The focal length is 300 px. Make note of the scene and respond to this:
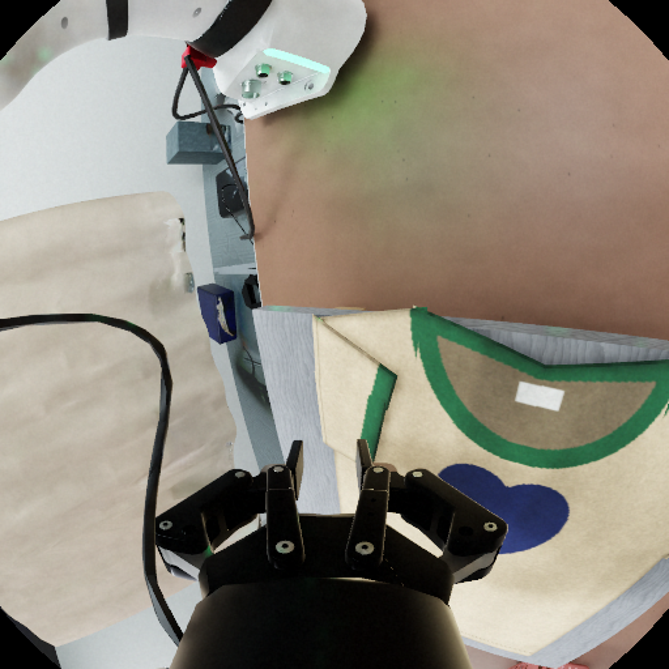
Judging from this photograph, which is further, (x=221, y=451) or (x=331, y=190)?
(x=221, y=451)

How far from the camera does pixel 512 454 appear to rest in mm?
145

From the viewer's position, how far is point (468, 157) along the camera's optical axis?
207 millimetres

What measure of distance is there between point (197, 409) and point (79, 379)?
0.374 meters

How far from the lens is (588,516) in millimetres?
113

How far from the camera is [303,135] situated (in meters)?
0.310

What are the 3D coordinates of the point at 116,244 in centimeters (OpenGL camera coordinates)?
(-54.9, 22.6, -58.8)

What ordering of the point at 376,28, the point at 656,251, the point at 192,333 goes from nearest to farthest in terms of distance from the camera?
the point at 656,251 < the point at 376,28 < the point at 192,333

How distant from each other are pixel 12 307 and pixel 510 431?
89.4cm

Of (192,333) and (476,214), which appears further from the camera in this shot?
(192,333)

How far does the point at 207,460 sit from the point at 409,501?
926mm

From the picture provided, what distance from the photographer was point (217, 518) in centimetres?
10.5

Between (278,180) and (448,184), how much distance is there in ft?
0.763

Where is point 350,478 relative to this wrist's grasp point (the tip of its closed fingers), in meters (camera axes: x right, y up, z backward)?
(0.018, -0.059, -0.074)

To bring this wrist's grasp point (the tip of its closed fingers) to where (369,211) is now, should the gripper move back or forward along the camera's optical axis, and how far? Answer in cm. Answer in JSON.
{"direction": "forward", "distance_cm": 11.1}

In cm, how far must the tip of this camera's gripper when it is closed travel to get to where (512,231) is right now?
22.0

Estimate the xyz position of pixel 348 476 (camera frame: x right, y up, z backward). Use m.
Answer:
(0.013, -0.131, -0.254)

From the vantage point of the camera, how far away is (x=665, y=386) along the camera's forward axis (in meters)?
0.077

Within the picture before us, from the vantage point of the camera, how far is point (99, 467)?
1.926 feet

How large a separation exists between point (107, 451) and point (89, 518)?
246mm

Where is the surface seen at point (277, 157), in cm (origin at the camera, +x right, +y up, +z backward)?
(-7.7, 23.9, -34.9)

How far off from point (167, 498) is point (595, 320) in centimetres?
106.3

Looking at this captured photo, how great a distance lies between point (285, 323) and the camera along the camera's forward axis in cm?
25.6

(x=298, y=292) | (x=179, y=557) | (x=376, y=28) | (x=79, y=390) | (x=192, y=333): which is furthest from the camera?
(x=192, y=333)

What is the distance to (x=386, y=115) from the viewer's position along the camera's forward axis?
239 mm

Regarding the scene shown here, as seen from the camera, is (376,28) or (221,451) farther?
(221,451)

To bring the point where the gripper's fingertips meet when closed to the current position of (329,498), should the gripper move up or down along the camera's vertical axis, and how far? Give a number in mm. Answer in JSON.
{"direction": "down", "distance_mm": 108}
